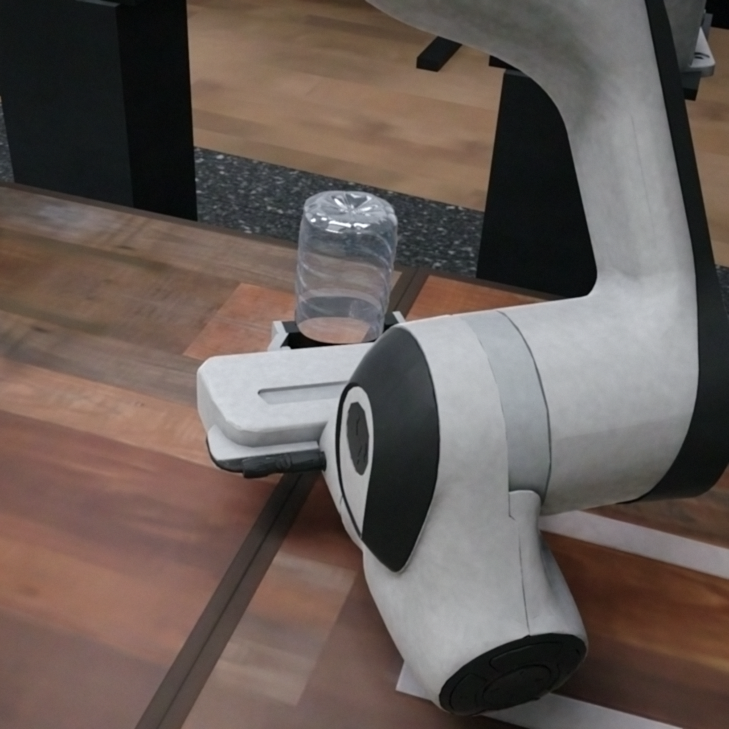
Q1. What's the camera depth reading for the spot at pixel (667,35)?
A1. 43.1 cm.

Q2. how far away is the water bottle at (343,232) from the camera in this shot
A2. 60.6 cm.

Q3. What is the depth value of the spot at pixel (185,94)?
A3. 111.4 cm.

